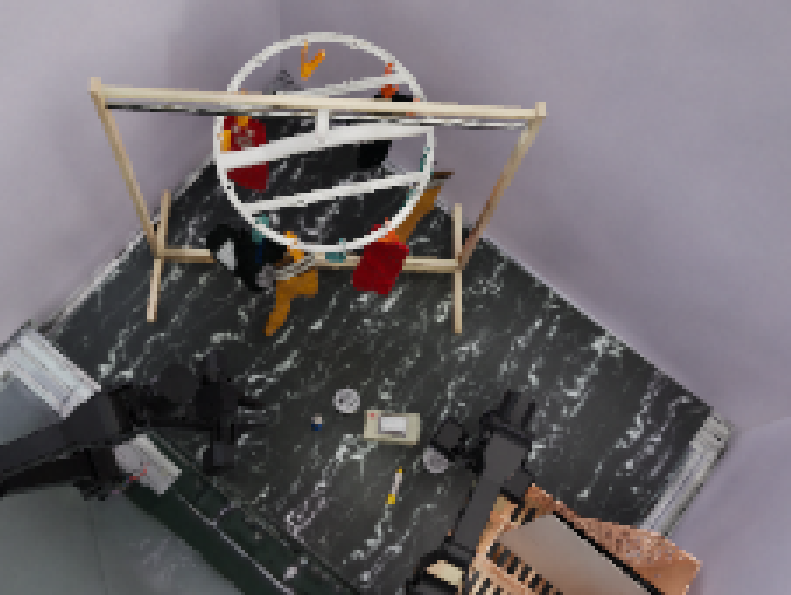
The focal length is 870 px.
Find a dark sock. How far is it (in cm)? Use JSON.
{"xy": [250, 271], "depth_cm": 140.1}
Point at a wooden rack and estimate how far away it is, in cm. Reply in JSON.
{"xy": [117, 148], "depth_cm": 128.2}
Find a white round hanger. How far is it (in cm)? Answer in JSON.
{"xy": [260, 225], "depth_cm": 131.3}
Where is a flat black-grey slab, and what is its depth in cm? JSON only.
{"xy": [607, 579], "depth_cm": 139.6}
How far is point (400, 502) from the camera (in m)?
1.644
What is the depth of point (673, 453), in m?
1.701
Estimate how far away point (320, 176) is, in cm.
179.3
